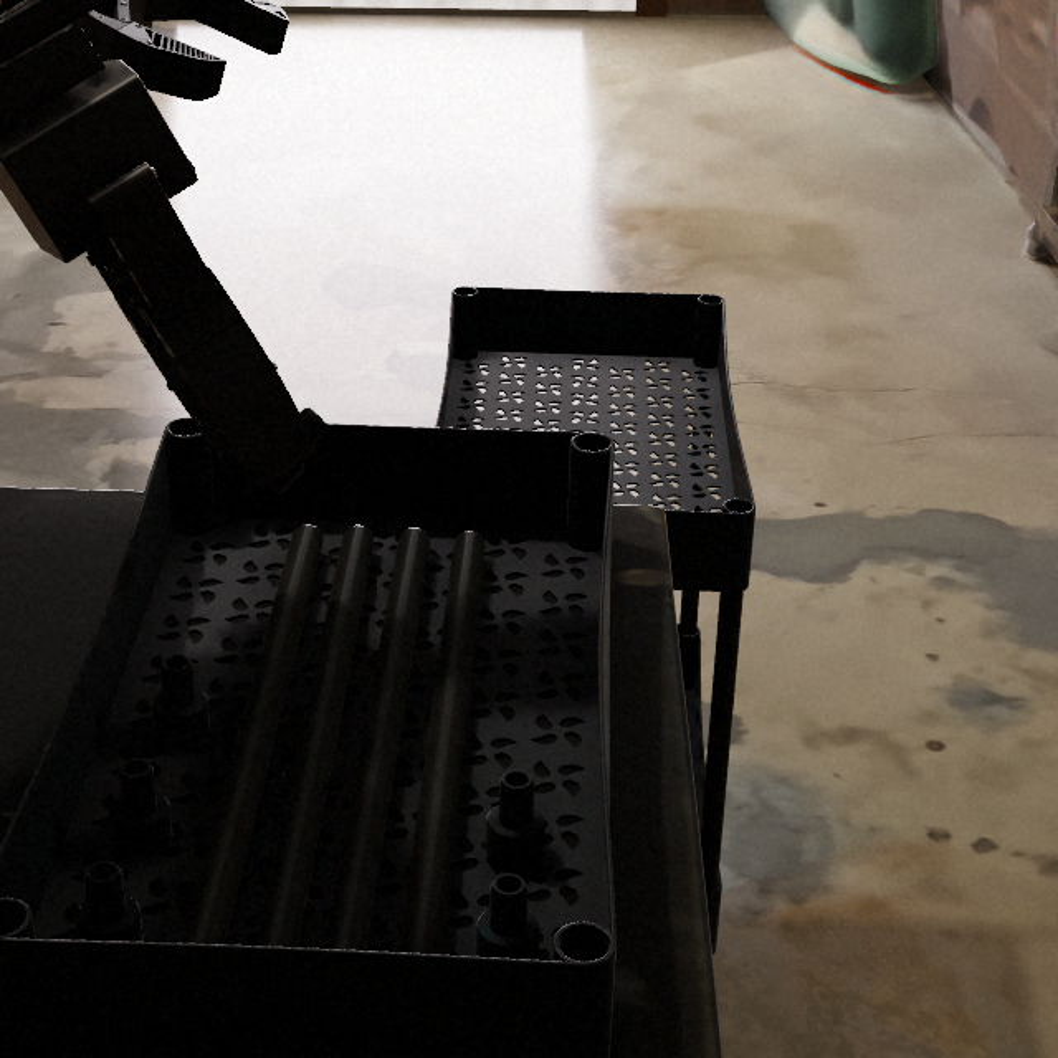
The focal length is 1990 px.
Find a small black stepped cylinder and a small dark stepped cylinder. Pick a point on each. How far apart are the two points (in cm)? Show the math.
Small black stepped cylinder: pixel (172, 714), depth: about 71.4 cm
Small dark stepped cylinder: pixel (133, 837), depth: about 66.4 cm
Difference in the image plane: about 3.6 cm
Depth difference = 71.4 - 66.4 = 5.0 cm
Distance = sqrt(difference in the image plane^2 + depth difference^2) = sqrt(3.6^2 + 5.0^2) = 6.2 cm
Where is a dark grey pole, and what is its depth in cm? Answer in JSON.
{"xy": [390, 655], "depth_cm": 75.1}
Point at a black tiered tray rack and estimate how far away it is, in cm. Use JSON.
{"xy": [645, 318], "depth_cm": 138.2}
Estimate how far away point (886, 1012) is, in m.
1.677
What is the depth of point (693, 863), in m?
0.678
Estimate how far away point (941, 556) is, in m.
2.361
